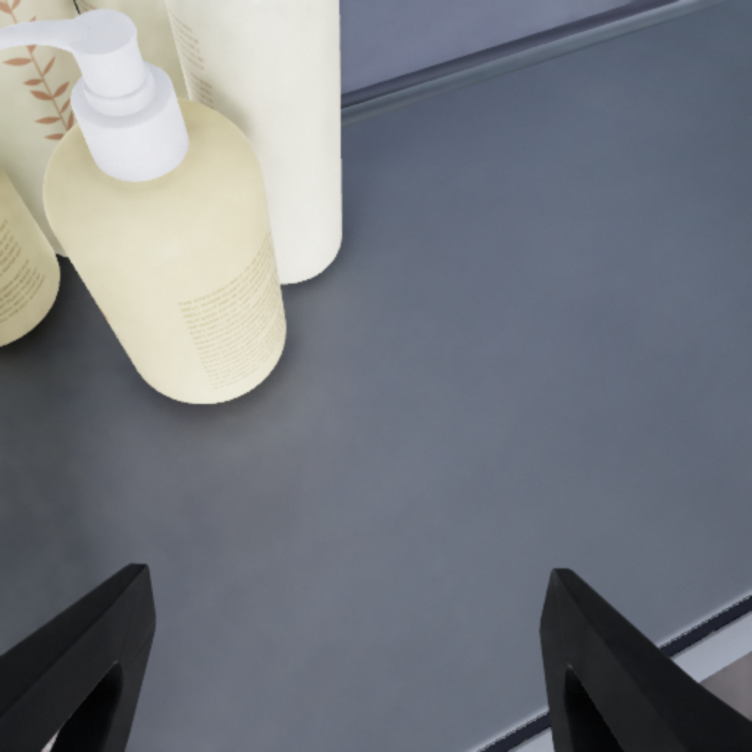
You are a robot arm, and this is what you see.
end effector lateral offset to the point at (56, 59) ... 118 mm left.
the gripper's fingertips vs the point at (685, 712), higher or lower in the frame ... Higher.
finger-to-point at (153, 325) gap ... 158 mm.
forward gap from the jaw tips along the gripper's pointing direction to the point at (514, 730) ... 87 mm.
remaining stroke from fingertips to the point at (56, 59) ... 194 mm.
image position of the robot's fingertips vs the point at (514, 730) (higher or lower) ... Higher.
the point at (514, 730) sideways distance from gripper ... 56 mm right.
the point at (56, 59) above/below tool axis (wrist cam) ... 70 mm up.
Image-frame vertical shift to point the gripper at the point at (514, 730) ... Down.
